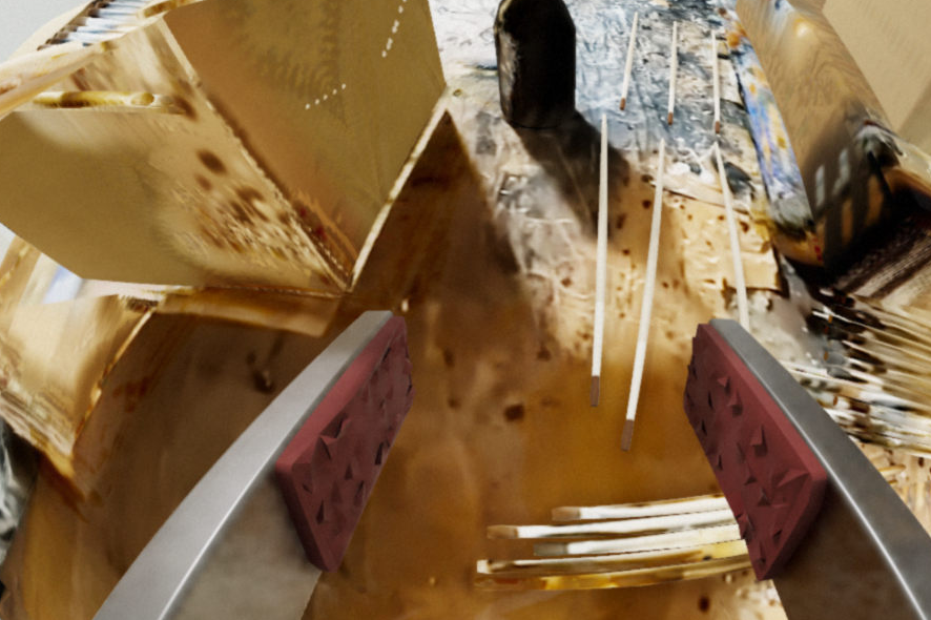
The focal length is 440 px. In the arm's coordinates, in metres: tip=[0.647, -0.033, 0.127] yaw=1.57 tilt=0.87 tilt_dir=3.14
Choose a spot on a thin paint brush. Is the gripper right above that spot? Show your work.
Thin paint brush: pixel (740, 279)
Spot straight below the gripper: (540, 468)
Offset right in the image ≈ 0.103 m
Offset up in the image ≈ 0.095 m
Image right, in the arm's axes = (cos(yaw), sin(yaw)) = (cos(1.57), sin(1.57)) = (0.001, 1.000)
Image up, in the arm's axes = (-sin(yaw), cos(yaw)) = (-1.000, 0.001)
Move = offset right × image right + offset up × image up = 0.103 × (0.001, 1.000) + 0.095 × (-1.000, 0.001) = (-0.095, 0.103) m
Target = tip + move = (0.647, -0.033) + (-0.095, 0.103) = (0.552, 0.070) m
Distance to move = √((-0.095)² + 0.103²) = 0.140 m
Lined up (within 0.02 m)? 0.140 ≥ 0.02, so no
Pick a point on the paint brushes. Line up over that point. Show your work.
Paint brushes: pixel (599, 528)
Spot straight below the gripper: (540, 468)
Offset right in the image ≈ 0.024 m
Offset up in the image ≈ -0.025 m
Image right, in the arm's axes = (cos(yaw), sin(yaw)) = (cos(1.57), sin(1.57)) = (0.001, 1.000)
Image up, in the arm's axes = (-sin(yaw), cos(yaw)) = (-1.000, 0.001)
Move = offset right × image right + offset up × image up = 0.024 × (0.001, 1.000) + (-0.025) × (-1.000, 0.001) = (0.025, 0.024) m
Target = tip + move = (0.647, -0.033) + (0.025, 0.024) = (0.672, -0.009) m
Distance to move = √(0.025² + 0.024²) = 0.035 m
Lined up to begin with (within 0.02 m)? 0.035 ≥ 0.02, so no
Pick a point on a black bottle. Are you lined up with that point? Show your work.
Black bottle: pixel (539, 76)
Spot straight below the gripper: (540, 468)
Offset right in the image ≈ -0.005 m
Offset up in the image ≈ 0.215 m
Image right, in the arm's axes = (cos(yaw), sin(yaw)) = (cos(1.57), sin(1.57)) = (0.001, 1.000)
Image up, in the arm's axes = (-sin(yaw), cos(yaw)) = (-1.000, 0.001)
Move = offset right × image right + offset up × image up = -0.005 × (0.001, 1.000) + 0.215 × (-1.000, 0.001) = (-0.215, -0.005) m
Target = tip + move = (0.647, -0.033) + (-0.215, -0.005) = (0.432, -0.038) m
Distance to move = √((-0.215)² + (-0.005)²) = 0.215 m
Lined up (within 0.02 m)? 0.215 ≥ 0.02, so no
